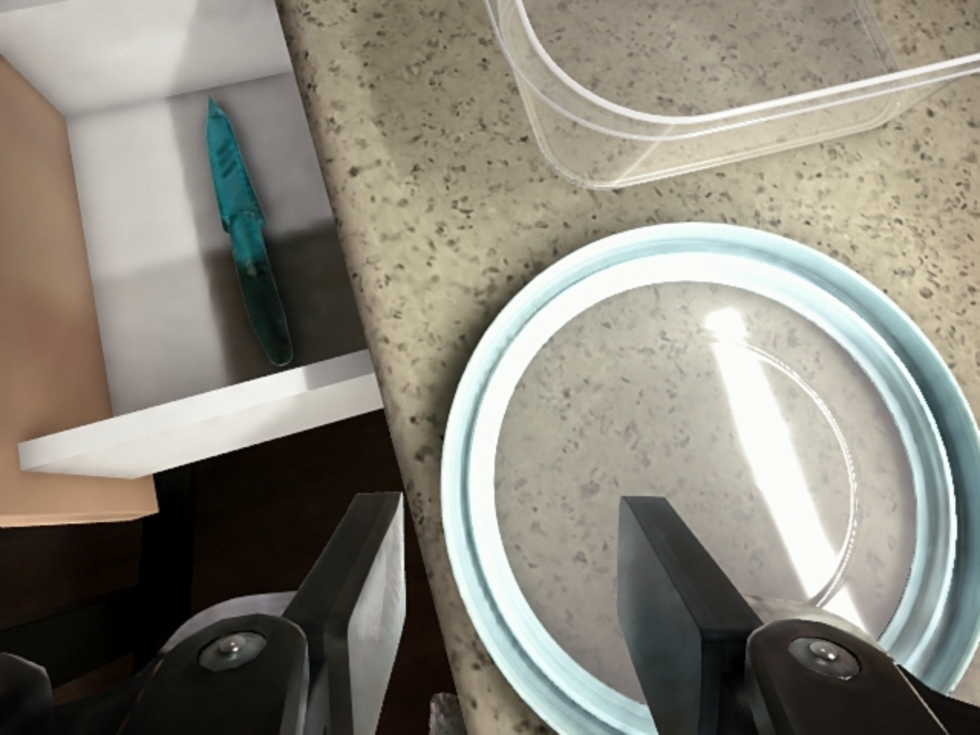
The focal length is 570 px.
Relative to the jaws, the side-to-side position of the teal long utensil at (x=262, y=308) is 14 cm to the left.
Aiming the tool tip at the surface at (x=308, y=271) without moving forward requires 12 cm to the left and 5 cm up.
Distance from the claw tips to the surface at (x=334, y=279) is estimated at 29 cm.
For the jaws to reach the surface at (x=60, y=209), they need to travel 25 cm to the left, 9 cm up and 25 cm forward.
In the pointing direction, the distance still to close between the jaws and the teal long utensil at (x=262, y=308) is 24 cm.
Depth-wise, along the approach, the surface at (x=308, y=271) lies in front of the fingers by 27 cm.
